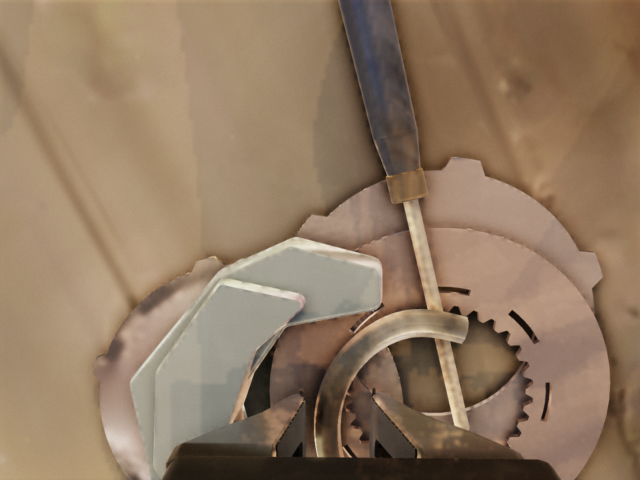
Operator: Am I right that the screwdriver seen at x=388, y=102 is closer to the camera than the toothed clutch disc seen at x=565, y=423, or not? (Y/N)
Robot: Y
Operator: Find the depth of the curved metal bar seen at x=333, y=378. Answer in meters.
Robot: 0.164 meters
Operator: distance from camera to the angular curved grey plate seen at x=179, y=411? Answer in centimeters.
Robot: 15.7 centimeters
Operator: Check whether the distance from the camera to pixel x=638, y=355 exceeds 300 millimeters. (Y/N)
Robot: N
